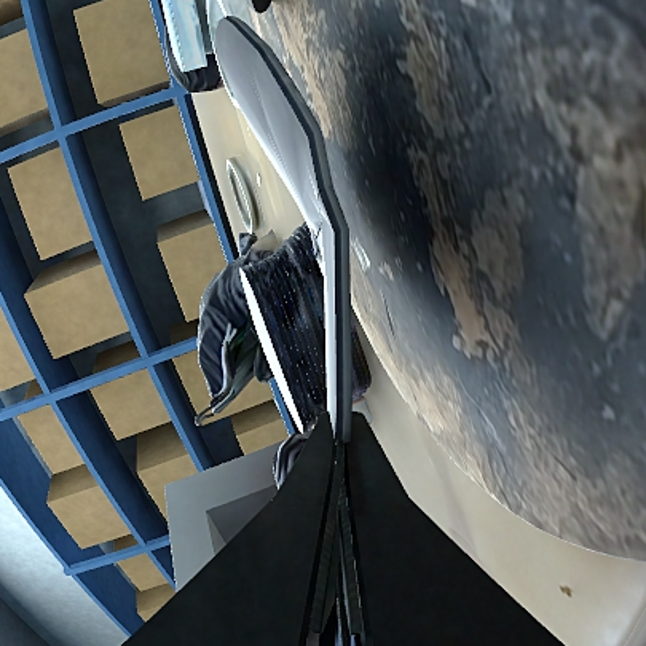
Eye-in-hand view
The real-world distance between the point at (476, 241) and the dark insole at (284, 142) is approximately 5.1 cm.
The depth at the dark insole at (284, 142) is 11.6 cm.
The distance between the lens and the point at (570, 259) is 8.7 cm.
The Euclidean distance from the point at (476, 294) to the point at (385, 225) measures 5.4 cm.
Of the point at (476, 294) and the point at (385, 225), the one nearer the lens is the point at (476, 294).
From the lens, the point at (386, 506) is about 6.5 cm away.
